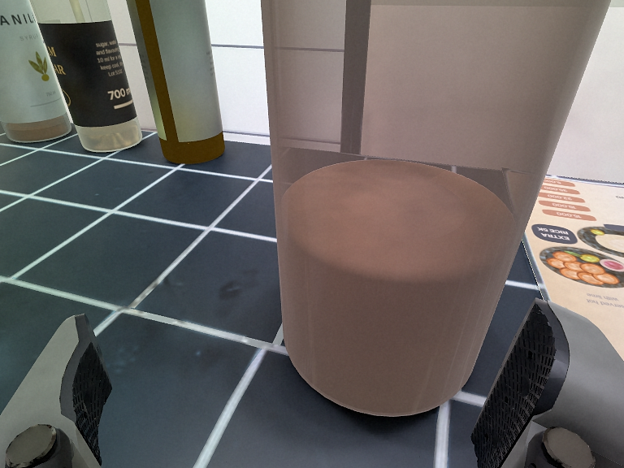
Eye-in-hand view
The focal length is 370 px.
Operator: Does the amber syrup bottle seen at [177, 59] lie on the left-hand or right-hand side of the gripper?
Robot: left
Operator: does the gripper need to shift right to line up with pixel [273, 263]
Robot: no
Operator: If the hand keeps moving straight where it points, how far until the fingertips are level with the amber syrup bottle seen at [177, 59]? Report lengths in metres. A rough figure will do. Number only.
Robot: 0.30
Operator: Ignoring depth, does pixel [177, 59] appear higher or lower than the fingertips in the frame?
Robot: higher
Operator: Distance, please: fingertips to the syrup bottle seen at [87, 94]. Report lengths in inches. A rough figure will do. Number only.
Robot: 17
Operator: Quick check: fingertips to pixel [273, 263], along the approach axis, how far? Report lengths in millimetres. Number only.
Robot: 121
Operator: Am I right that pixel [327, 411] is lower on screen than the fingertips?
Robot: yes
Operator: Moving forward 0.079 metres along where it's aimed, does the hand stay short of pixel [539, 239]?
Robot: yes
